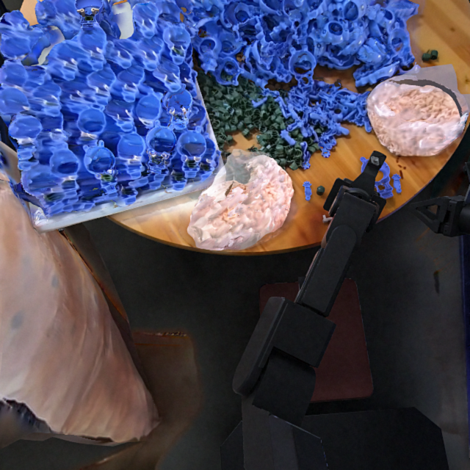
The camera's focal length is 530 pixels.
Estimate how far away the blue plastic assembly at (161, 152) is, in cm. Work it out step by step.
Actual size ≈ 9.5 cm
Edges: (161, 125), (161, 171)
Apparent size = 171 - 125 = 46 px
Distance = focal length * actual size / apparent size = 530 * 9.5 / 46 = 109.5 cm
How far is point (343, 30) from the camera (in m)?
1.171
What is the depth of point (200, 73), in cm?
124.9
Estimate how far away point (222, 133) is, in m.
1.183
